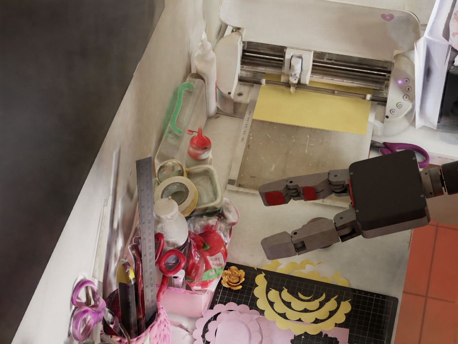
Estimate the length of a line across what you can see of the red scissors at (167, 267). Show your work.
Real span ≈ 4.0 cm
Endpoints: (158, 268), (182, 267)
Span in pixels = √((182 - 158)² + (268 - 267)²) = 24 px
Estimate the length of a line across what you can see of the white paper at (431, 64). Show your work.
Real span ≈ 6.1 cm
Endpoints: (414, 62), (447, 66)
Span in pixels = √((447 - 414)² + (66 - 62)²) = 33 px
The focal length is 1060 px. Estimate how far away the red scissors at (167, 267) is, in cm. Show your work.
Distance = focal length · real span / span in pixels = 1060 · 4.0 / 24 = 176.7 cm
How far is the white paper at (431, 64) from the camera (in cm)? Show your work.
Distance = focal length · real span / span in pixels = 1060 · 6.1 / 33 = 195.9 cm
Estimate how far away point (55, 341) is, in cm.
149.4
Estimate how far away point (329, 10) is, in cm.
200.3
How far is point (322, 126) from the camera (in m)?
2.026
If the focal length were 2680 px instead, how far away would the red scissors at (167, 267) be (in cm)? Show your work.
Distance = focal length · real span / span in pixels = 2680 · 4.0 / 24 = 446.7 cm
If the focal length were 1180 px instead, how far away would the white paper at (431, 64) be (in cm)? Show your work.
Distance = focal length · real span / span in pixels = 1180 · 6.1 / 33 = 218.1 cm
